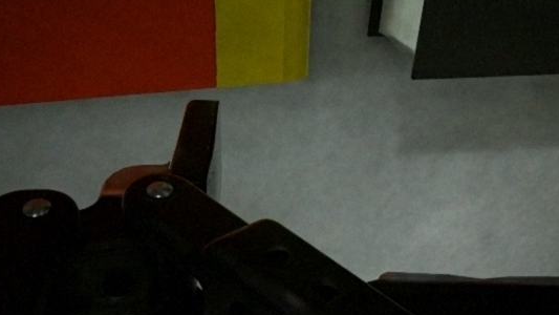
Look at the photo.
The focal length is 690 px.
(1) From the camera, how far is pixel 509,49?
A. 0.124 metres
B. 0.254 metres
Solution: B
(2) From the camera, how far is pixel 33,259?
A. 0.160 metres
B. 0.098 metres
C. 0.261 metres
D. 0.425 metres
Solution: B
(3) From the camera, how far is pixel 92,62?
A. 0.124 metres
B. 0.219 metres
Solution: B
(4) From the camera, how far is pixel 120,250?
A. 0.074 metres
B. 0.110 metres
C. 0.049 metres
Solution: B
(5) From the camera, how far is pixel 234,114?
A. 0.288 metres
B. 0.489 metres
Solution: A
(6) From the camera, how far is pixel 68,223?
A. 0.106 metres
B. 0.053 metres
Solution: A
